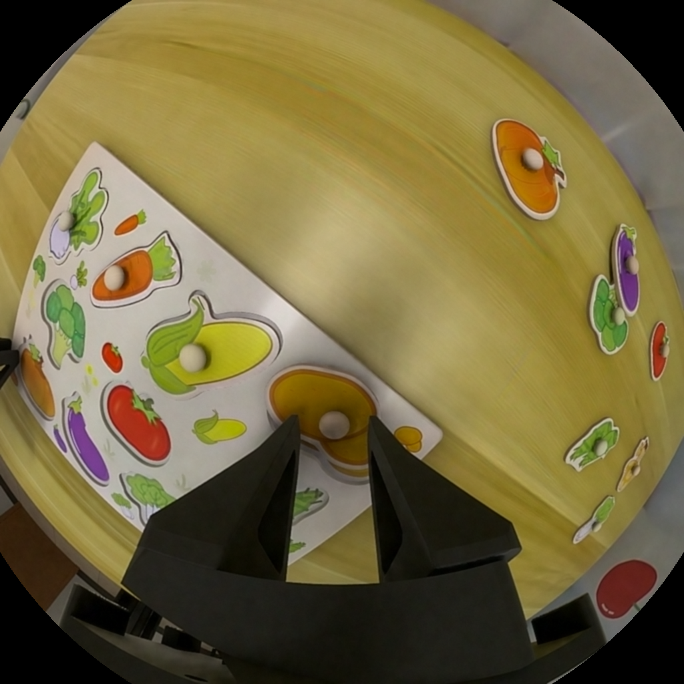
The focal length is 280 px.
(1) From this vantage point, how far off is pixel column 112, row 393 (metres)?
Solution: Roughly 0.131m.
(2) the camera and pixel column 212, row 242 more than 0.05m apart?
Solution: Yes.
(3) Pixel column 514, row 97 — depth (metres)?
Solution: Roughly 0.111m.
